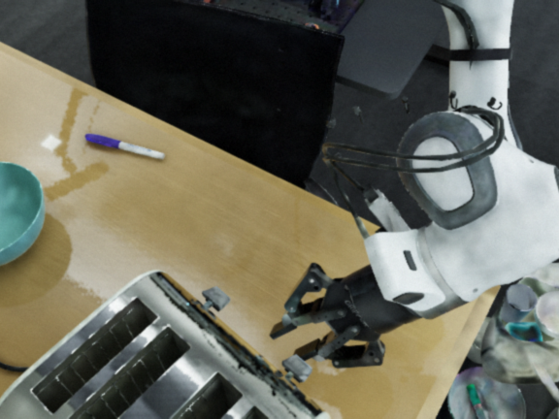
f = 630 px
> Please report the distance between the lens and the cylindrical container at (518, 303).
roughly 155.2 centimetres
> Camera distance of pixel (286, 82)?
roughly 104.4 centimetres
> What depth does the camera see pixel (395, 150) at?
roughly 203.6 centimetres
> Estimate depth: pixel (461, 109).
roughly 62.9 centimetres
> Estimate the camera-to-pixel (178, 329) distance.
roughly 64.3 centimetres
